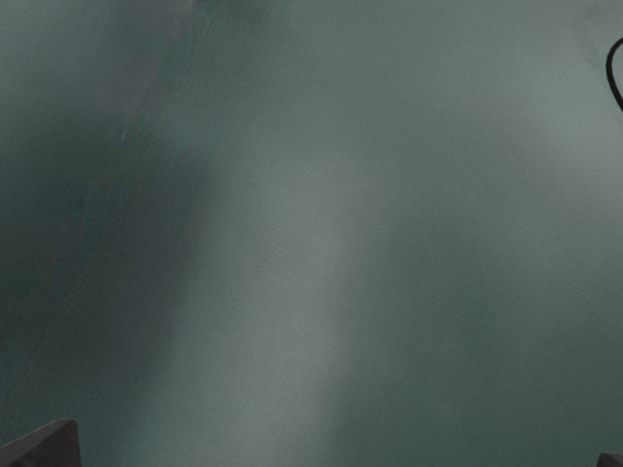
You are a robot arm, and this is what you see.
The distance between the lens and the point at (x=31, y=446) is 0.09 m.
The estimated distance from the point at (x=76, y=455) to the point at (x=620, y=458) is 0.09 m.
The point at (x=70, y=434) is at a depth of 0.10 m.
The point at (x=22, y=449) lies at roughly 0.09 m from the camera.
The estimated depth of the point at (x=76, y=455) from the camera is 0.11 m.
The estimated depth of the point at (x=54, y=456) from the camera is 0.10 m.
